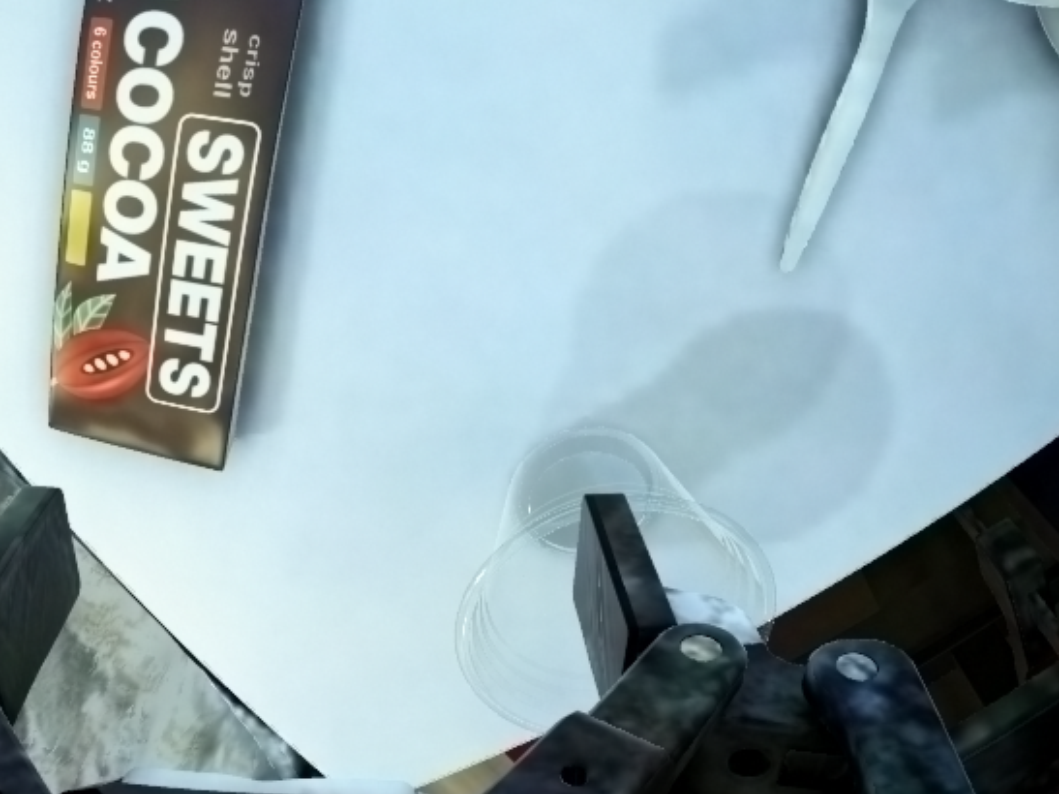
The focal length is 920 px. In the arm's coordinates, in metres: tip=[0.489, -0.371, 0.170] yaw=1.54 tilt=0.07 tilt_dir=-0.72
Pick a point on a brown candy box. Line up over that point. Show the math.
Brown candy box: at (225, 47)
Spot straight below the gripper: (381, 264)
Gap right in the image ≈ -0.042 m
Gap up in the image ≈ 0.072 m
Image right, in the arm's axes = (cos(yaw), sin(yaw)) = (cos(1.54), sin(1.54)) = (0.031, 1.000)
Image up, in the arm's axes = (-sin(yaw), cos(yaw)) = (-1.000, 0.031)
Move = gap right * image right + gap up * image up = -0.042 * (0.031, 1.000) + 0.072 * (-1.000, 0.031) = (-0.073, -0.040) m
New position = tip + move = (0.489, -0.371) + (-0.073, -0.040) = (0.416, -0.411) m
Length of the move = sqrt((-0.073)^2 + (-0.040)^2) = 0.083 m
Lined up before moving (within 0.02 m)? 0.083 >= 0.02, so no
